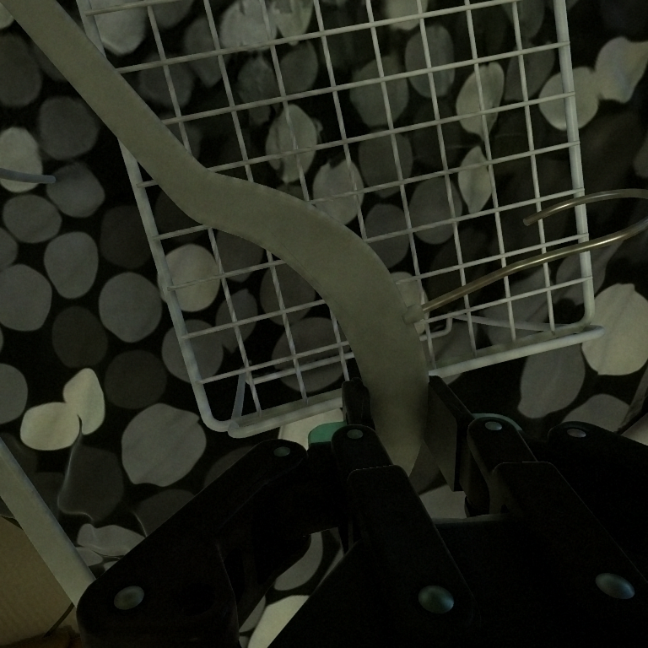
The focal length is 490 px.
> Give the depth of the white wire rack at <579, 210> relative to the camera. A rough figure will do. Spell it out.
Thirty centimetres
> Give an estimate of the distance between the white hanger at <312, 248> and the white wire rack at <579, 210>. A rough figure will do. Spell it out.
Twenty-two centimetres
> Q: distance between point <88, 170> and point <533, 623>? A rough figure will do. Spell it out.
Forty-one centimetres
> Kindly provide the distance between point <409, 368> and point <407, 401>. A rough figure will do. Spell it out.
One centimetre
